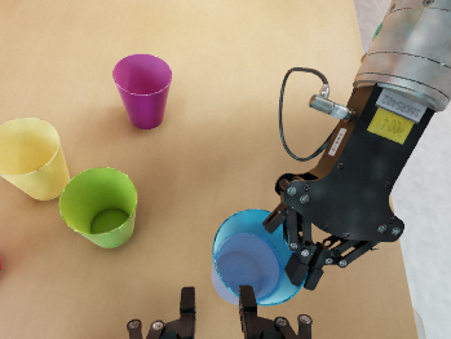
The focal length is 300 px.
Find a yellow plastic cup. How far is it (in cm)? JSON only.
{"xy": [26, 153], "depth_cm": 36.4}
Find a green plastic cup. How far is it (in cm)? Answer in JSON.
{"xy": [114, 203], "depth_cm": 36.9}
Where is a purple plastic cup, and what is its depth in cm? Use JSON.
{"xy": [145, 78], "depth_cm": 42.7}
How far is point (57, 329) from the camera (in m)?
0.311
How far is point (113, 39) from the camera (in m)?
0.523
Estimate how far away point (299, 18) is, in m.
0.615
